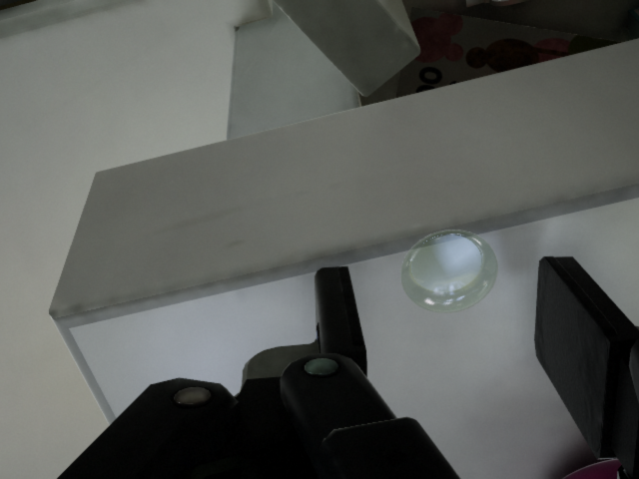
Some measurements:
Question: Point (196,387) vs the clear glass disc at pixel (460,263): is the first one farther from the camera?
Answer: no

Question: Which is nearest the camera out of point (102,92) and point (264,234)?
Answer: point (264,234)

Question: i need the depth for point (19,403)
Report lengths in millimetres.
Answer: I'd say 479 millimetres.

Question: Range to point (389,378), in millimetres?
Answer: That's 195 millimetres.

